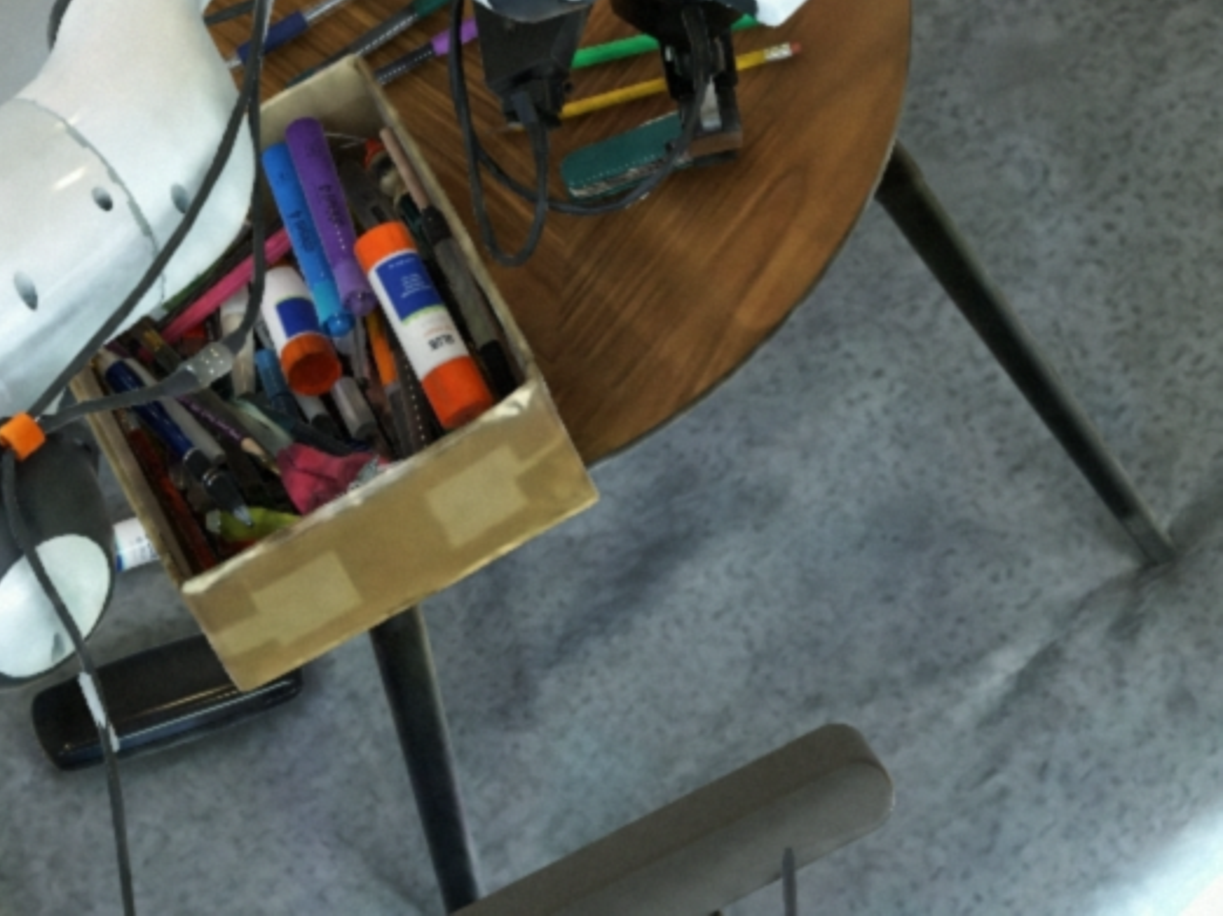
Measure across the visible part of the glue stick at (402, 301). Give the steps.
Actual size ≈ 2.7 cm
Opposite edges: (384, 311), (435, 285)
Size in pixels = √((435 − 384)² + (311 − 285)²) = 57 px
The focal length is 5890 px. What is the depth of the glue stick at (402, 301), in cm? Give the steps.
Depth = focal length × actual size / size in pixels = 5890 × 2.7 / 57 = 279.0 cm
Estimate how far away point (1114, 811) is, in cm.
324.4
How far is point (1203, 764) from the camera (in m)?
3.254
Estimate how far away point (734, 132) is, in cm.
281.0
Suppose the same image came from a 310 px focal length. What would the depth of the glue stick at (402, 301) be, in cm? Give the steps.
Depth = focal length × actual size / size in pixels = 310 × 2.7 / 57 = 14.7 cm
